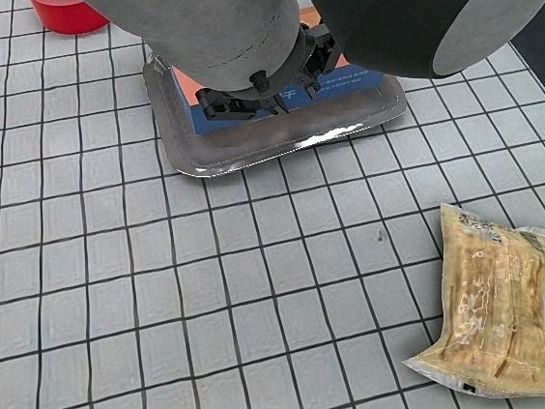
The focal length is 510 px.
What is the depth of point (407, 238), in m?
0.459
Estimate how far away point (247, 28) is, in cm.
26.0
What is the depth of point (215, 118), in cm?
41.3
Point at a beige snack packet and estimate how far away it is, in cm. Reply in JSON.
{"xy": [506, 310], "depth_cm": 38.3}
